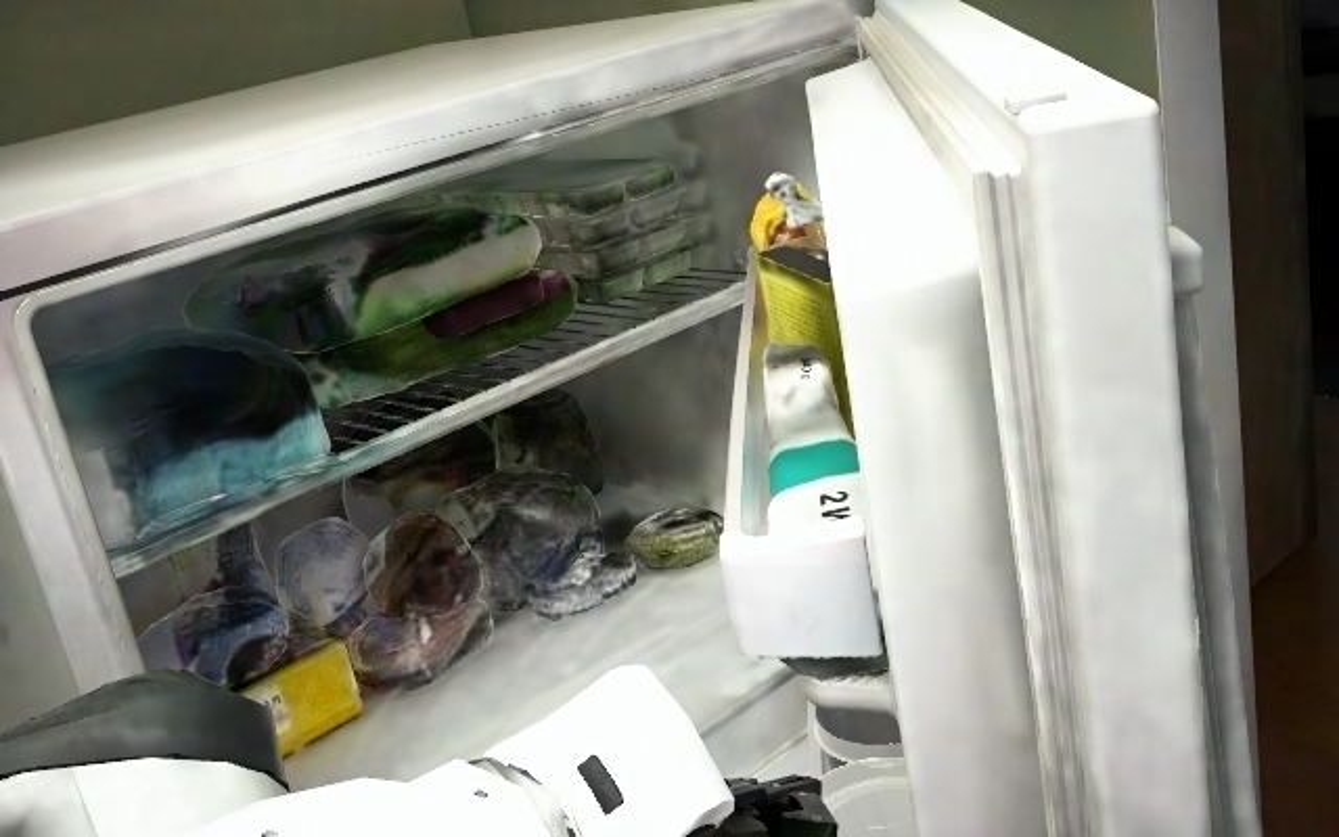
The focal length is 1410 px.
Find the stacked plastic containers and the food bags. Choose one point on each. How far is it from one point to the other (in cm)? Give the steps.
Stacked plastic containers: pixel (595, 258), depth: about 127.3 cm
Food bags: pixel (379, 668), depth: about 123.4 cm
Difference across the image: about 40.8 cm
Depth difference = 127.3 - 123.4 = 3.9 cm
Total distance = sqrt(difference across the image^2 + depth difference^2) = sqrt(40.8^2 + 3.9^2) = 41.0 cm
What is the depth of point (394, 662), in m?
1.23
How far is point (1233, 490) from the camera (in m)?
1.29
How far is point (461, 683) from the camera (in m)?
1.25
